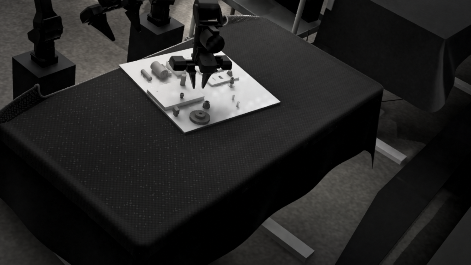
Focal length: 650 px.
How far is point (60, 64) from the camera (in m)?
2.07
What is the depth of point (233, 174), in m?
1.81
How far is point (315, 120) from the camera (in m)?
2.09
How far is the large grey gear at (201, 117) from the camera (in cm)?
198.1
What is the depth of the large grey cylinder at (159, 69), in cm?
211.2
